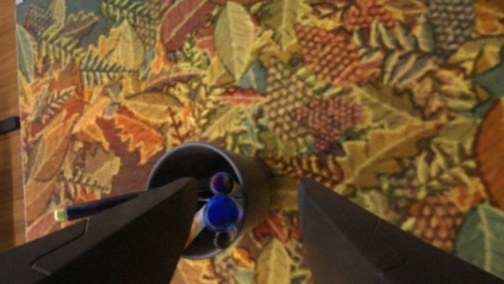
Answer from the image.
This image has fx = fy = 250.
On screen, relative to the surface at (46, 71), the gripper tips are lower.
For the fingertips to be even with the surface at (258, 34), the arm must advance 220 mm.
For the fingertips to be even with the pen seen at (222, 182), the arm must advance 25 mm.
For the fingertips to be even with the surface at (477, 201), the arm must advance 83 mm.
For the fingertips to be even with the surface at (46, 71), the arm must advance 296 mm.
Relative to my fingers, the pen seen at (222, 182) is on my left.
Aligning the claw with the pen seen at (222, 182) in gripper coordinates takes 14 mm left and 16 mm down.
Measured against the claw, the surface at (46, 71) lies left.
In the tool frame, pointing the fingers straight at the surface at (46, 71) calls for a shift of 305 mm left and 20 mm down.
